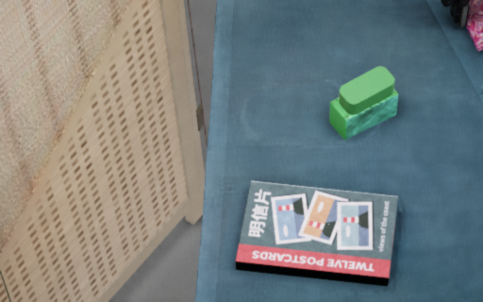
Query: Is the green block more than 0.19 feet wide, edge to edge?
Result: yes
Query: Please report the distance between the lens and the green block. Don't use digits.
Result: five feet
